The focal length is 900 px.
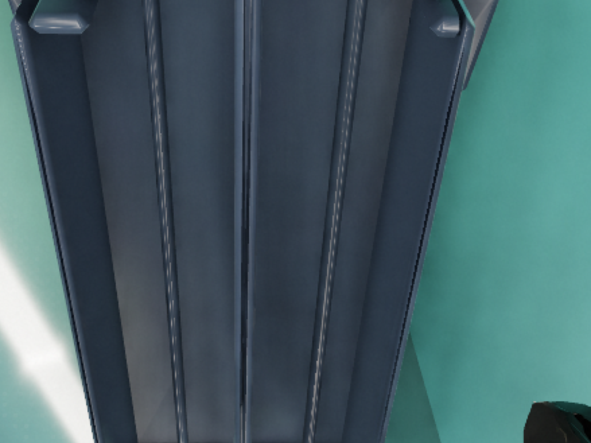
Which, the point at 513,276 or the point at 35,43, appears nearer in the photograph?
the point at 35,43

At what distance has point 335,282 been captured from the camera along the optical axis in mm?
143

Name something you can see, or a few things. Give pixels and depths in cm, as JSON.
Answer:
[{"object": "dark plastic housing", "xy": [225, 247], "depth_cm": 13.8}]

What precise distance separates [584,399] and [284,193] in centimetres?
7.3

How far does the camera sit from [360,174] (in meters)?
0.130

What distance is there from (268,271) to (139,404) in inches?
1.52

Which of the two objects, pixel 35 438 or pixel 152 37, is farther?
pixel 35 438

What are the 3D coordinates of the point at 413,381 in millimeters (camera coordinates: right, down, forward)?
(21, 28, 163)

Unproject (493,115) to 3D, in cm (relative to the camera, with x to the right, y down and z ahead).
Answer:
(2.7, -1.5, 12.8)

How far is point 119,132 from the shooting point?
124 millimetres

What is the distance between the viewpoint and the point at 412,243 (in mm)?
109

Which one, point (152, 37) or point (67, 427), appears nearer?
point (152, 37)

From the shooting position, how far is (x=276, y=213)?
134mm

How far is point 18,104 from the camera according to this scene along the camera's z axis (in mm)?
124

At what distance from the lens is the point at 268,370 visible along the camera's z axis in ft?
0.509

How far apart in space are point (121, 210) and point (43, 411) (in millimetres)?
52

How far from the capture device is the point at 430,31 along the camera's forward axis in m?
0.103

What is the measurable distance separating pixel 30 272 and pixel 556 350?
0.089 metres
